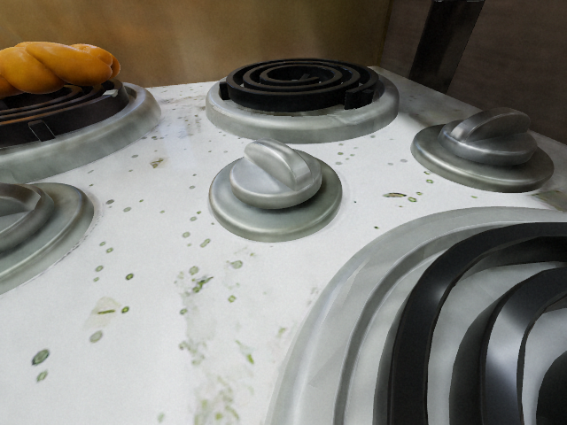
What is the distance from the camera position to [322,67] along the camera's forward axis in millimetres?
172

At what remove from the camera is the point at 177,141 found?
13.1cm

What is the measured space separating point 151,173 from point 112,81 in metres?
0.102

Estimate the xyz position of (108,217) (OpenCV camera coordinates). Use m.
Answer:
(-0.065, 0.002, 0.087)

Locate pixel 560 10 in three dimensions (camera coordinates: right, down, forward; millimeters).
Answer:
(129, -95, 109)

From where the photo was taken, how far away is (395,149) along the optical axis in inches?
4.61

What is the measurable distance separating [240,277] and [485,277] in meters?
0.063

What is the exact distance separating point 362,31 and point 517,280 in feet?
0.817

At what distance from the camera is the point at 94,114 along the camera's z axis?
0.126 metres

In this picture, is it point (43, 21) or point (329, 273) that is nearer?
point (329, 273)

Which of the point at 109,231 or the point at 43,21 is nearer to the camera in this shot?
the point at 109,231

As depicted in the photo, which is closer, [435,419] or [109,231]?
[435,419]

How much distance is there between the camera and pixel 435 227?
2.49 inches

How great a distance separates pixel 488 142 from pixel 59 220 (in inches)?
6.43

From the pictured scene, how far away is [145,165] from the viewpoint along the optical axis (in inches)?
4.46

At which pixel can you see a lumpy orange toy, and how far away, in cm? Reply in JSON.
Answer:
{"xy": [16, 76], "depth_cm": 12.4}

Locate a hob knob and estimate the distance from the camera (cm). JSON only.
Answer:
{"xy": [275, 169], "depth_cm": 7.9}

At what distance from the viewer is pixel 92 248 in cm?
7.6

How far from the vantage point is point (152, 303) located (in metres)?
0.062
